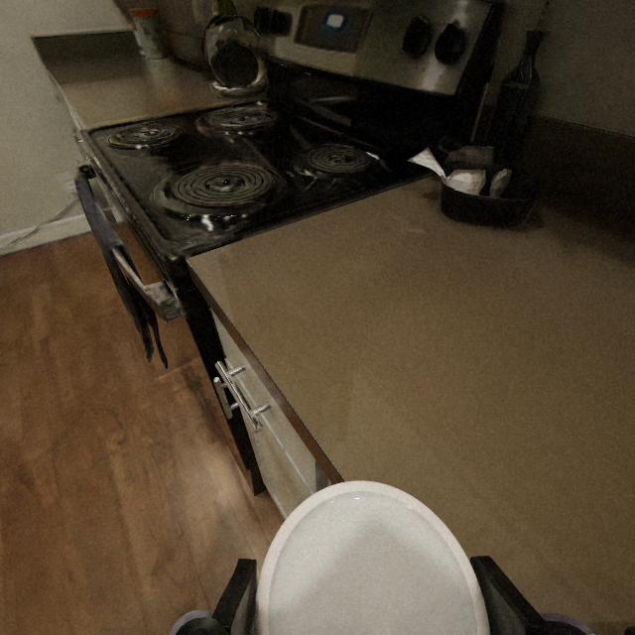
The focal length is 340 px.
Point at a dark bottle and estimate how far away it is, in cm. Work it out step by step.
Pixel: (502, 134)
Endpoints: (505, 76), (537, 88)
Apparent size = sqrt((537 - 505)^2 + (88 - 76)^2) = 34 px
Physical size: about 5.6 cm
Depth = focal length * physical size / apparent size = 340 * 5.6 / 34 = 56.0 cm
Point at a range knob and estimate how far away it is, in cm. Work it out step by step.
Pixel: (444, 43)
Endpoints: (437, 39), (462, 51)
Apparent size = sqrt((462 - 437)^2 + (51 - 39)^2) = 28 px
Physical size: about 4.9 cm
Depth = focal length * physical size / apparent size = 340 * 4.9 / 28 = 59.5 cm
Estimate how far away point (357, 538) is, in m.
0.135
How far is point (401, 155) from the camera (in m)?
0.768
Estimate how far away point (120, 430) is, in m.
1.281
